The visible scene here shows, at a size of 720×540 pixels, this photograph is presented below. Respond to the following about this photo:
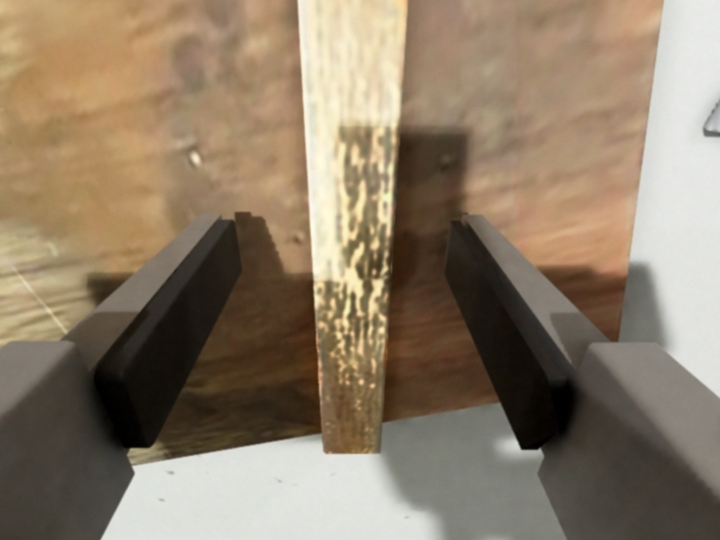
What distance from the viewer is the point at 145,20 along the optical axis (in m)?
0.076

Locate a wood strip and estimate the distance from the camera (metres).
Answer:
[344, 30], 0.073 metres

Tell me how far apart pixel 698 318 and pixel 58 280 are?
216 millimetres

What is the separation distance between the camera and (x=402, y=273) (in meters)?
0.106

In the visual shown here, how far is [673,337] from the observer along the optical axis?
0.151 meters

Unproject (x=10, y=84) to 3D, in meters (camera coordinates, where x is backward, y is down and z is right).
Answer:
(-0.080, -0.039, -0.075)

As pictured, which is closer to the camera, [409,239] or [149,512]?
[409,239]

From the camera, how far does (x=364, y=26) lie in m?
0.073

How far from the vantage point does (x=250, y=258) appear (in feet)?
0.334

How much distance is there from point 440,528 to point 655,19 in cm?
23.8

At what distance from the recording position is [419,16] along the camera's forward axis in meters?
0.078

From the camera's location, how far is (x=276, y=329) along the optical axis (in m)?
0.113

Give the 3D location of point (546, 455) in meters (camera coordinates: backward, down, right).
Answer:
(-0.045, 0.022, 0.022)

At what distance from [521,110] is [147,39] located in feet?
0.264

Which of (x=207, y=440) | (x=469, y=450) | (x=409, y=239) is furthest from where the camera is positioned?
(x=469, y=450)

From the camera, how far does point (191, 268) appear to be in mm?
59

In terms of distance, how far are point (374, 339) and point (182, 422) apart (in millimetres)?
78

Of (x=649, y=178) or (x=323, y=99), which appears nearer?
(x=323, y=99)
